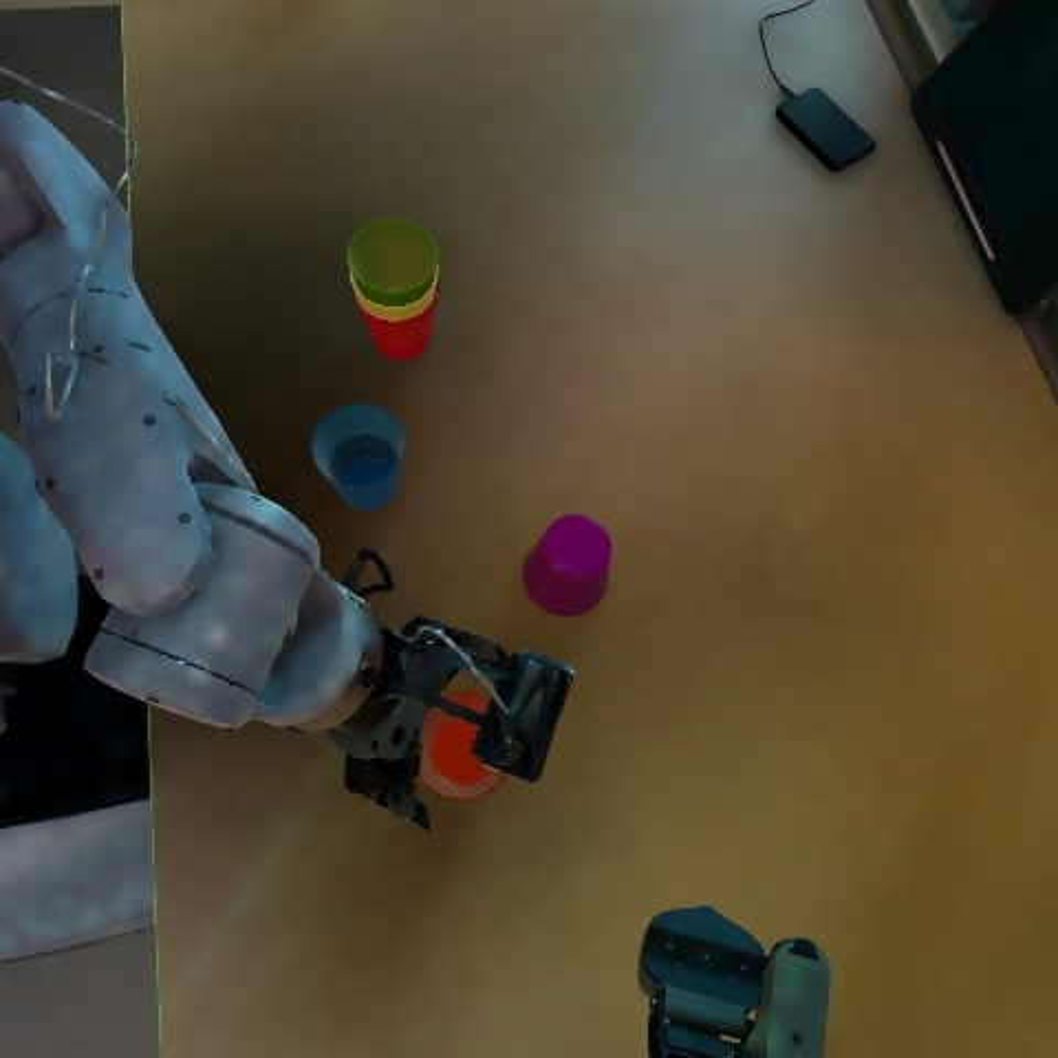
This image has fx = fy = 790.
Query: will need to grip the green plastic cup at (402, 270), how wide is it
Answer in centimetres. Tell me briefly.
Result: About 7.7 centimetres, judging by the image.
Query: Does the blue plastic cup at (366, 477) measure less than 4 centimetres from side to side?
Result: no
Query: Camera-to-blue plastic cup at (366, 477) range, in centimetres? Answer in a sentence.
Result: The camera is 70.0 centimetres from the blue plastic cup at (366, 477).
